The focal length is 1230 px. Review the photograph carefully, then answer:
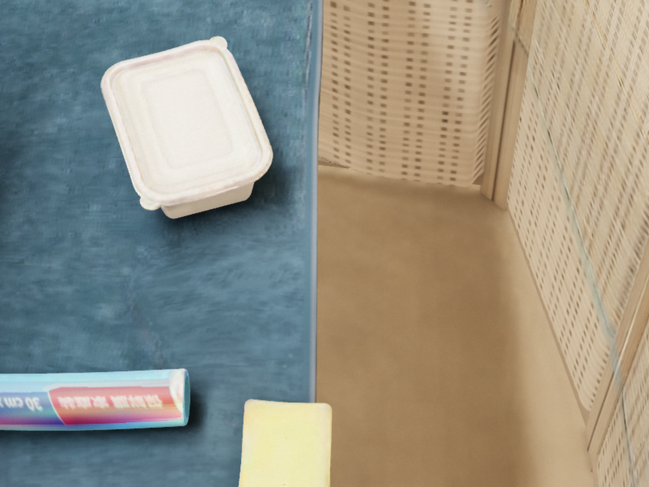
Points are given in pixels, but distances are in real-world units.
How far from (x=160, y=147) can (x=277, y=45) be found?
22.1 cm

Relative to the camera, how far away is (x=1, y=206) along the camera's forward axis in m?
1.128

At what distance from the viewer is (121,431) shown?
3.216 feet

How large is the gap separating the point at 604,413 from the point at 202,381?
0.834 meters

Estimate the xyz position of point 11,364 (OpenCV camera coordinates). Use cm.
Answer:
(-26.0, 10.0, 102.2)

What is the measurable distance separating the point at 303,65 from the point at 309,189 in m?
0.164

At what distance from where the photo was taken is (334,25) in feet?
6.051

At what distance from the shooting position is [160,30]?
4.173 ft

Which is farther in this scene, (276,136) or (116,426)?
(276,136)

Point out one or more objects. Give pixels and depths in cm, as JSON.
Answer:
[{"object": "long blue roll", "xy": [0, 404], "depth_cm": 95.3}]

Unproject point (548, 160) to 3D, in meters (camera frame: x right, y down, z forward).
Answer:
(0.319, -0.118, 1.759)

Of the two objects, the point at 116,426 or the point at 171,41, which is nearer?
the point at 116,426

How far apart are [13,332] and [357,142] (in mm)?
1057

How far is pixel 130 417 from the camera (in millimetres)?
954

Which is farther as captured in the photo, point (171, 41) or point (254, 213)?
point (171, 41)

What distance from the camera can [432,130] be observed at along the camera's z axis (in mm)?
1955

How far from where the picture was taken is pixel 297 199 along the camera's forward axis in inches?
44.34

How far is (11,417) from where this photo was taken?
0.955m
